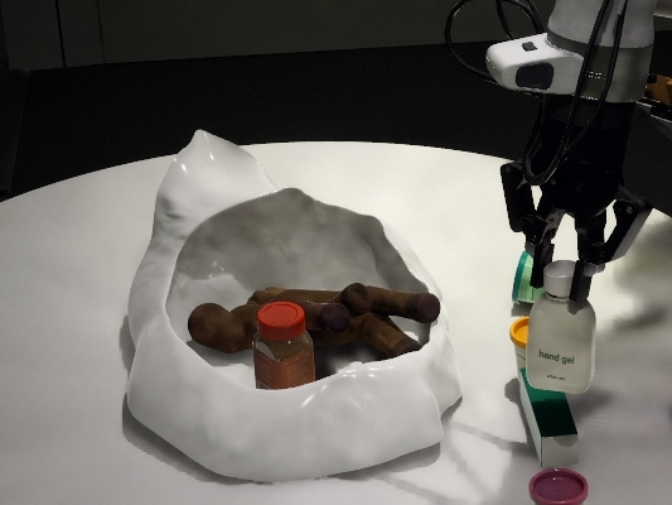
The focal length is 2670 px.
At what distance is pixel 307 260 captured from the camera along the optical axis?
2.629 metres

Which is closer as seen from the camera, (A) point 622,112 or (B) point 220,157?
(A) point 622,112

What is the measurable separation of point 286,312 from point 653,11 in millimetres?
461

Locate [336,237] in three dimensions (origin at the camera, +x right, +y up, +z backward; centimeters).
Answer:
(0.0, 1.4, -261.8)

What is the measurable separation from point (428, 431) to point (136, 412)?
0.886 ft

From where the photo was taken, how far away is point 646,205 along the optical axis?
7.252ft

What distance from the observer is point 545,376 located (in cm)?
230.2

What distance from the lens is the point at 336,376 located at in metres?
2.393

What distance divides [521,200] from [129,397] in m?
0.436

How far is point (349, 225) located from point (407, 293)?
0.137 meters

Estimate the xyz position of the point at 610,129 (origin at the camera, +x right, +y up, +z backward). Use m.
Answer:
(0.225, 0.101, -2.189)

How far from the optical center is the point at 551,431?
237.7 cm

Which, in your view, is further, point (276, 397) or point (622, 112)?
point (276, 397)

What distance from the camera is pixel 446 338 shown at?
2475 mm

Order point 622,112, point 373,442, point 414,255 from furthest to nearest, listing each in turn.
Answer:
point 414,255 → point 373,442 → point 622,112

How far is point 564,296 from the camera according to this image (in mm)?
2260

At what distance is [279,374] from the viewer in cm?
242.2
